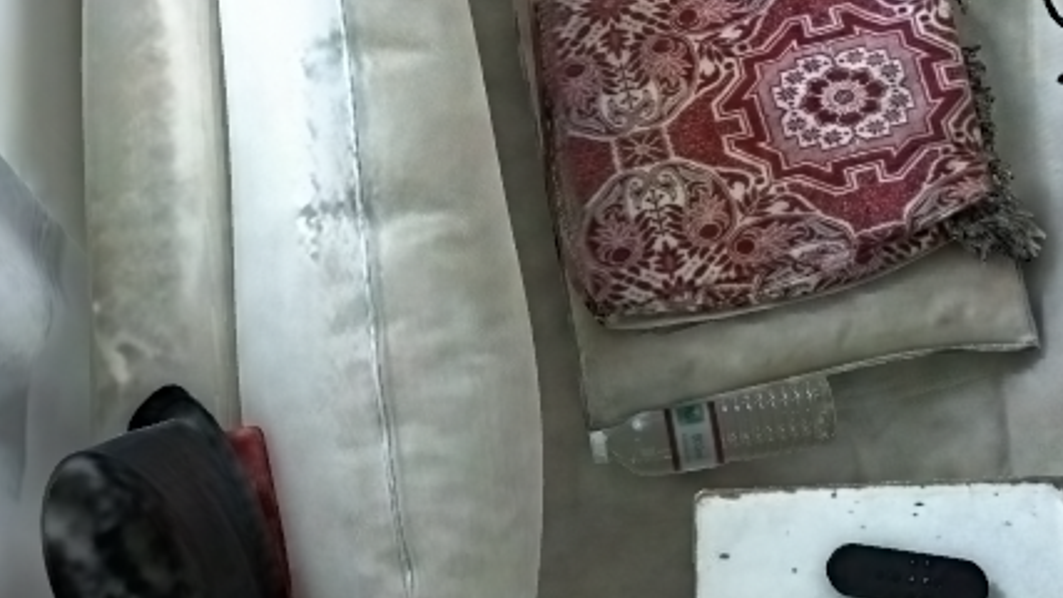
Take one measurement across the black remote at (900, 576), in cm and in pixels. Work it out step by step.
Actual span ~ 11.2 cm
Endpoints: (827, 566), (987, 589)
Span in pixels = sqrt((987 - 827)**2 + (589 - 566)**2) = 162 px
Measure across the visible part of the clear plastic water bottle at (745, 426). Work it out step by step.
Actual span ~ 18.9 cm
Endpoints: (607, 454), (833, 409)
Span in pixels = sqrt((833 - 607)**2 + (454 - 409)**2) = 230 px
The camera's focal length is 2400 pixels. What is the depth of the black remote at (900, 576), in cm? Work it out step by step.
Depth = focal length * actual span / span in pixels = 2400 * 11.2 / 162 = 165.9 cm
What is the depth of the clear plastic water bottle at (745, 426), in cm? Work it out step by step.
Depth = focal length * actual span / span in pixels = 2400 * 18.9 / 230 = 197.2 cm
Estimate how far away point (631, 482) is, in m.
2.017
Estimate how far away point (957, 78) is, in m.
1.957
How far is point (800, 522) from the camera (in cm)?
171.3
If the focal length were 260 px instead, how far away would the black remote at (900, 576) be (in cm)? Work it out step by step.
Depth = focal length * actual span / span in pixels = 260 * 11.2 / 162 = 18.0 cm
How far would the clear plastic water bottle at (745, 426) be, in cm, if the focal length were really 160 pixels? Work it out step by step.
Depth = focal length * actual span / span in pixels = 160 * 18.9 / 230 = 13.1 cm
